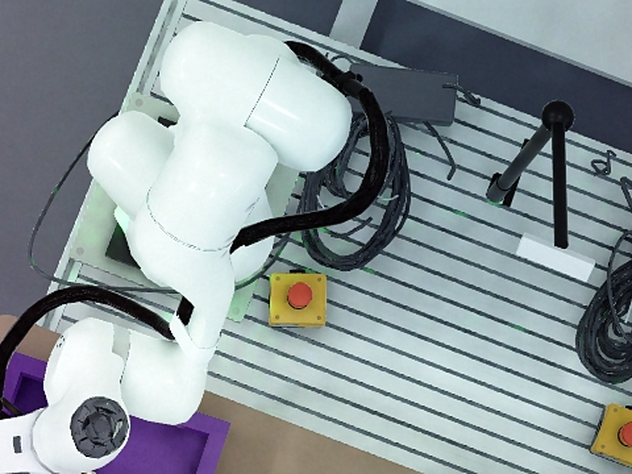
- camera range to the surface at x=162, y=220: 2.9 metres
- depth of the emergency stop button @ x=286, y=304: 3.5 metres
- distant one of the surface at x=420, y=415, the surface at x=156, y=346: the surface at x=420, y=415
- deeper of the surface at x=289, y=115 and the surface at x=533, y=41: the surface at x=533, y=41
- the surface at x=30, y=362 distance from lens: 3.4 metres
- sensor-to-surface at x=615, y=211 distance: 3.7 metres
